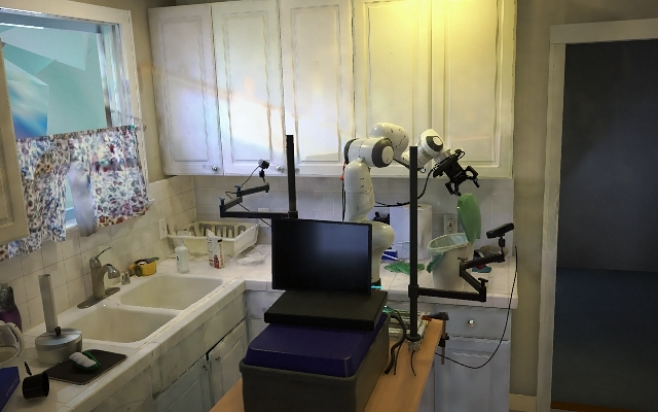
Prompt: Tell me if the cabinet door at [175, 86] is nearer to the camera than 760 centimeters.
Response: Yes

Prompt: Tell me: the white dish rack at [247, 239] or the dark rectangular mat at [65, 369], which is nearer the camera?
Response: The dark rectangular mat

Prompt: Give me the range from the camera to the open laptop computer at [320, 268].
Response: Approximately 207 centimeters

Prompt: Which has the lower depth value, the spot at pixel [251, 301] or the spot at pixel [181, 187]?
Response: The spot at pixel [251, 301]

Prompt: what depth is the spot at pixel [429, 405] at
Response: Approximately 278 centimeters

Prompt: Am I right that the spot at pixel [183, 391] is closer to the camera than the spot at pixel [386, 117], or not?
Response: Yes

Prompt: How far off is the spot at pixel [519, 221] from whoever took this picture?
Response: Approximately 308 centimeters

